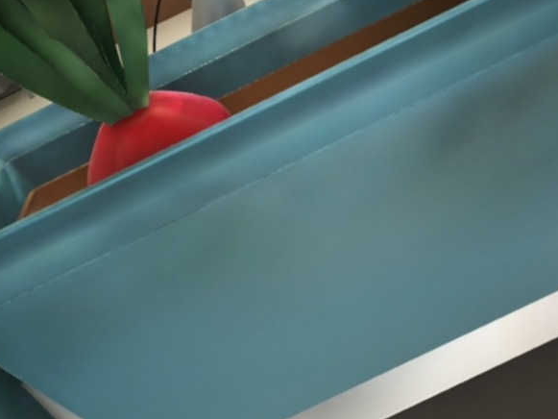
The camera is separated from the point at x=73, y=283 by 4.7 in.
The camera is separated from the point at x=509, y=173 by 5.3 in.
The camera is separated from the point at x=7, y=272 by 4.4 in.
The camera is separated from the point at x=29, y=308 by 4.7 in.
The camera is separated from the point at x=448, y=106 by 4.6 in.
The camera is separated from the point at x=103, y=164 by 5.2 in.
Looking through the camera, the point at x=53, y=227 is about 4.2 in away.
